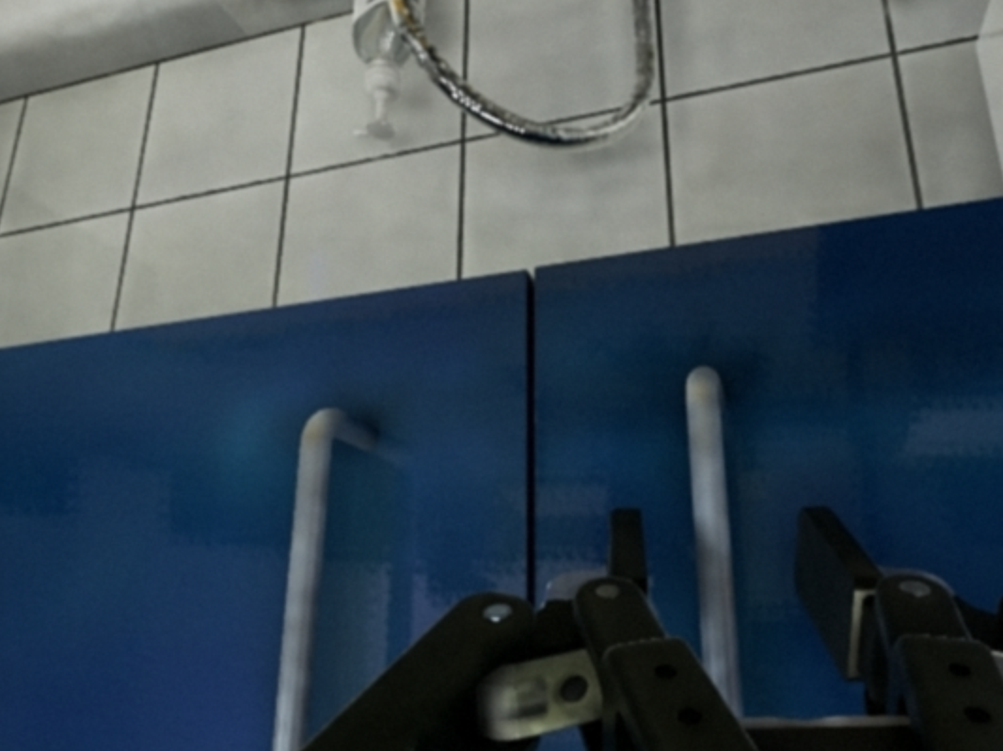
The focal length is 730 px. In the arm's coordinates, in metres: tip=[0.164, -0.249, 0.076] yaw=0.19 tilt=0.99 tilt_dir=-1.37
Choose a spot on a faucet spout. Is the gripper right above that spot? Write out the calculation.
Faucet spout: pixel (556, 140)
Where the gripper would land: (705, 366)
Error right in the picture ≈ -0.052 m
Error up in the picture ≈ -0.278 m (as if seen from straight overhead; perspective puts the point's pixel above the landing spot)
Picture right, in the arm's axes = (cos(yaw), sin(yaw)) = (cos(0.19), sin(0.19)) = (0.982, 0.189)
Picture up, in the arm's axes = (-sin(yaw), cos(yaw)) = (-0.189, 0.982)
Move = error right × picture right + error up × picture up = -0.052 × (0.982, 0.189) + (-0.278) × (-0.189, 0.982) = (0.001, -0.283) m
New position = tip + move = (0.164, -0.249) + (0.001, -0.283) = (0.165, -0.532) m
Distance to move = √(0.001² + (-0.283)²) = 0.283 m
Lined up (within 0.02 m)? 0.283 ≥ 0.02, so no
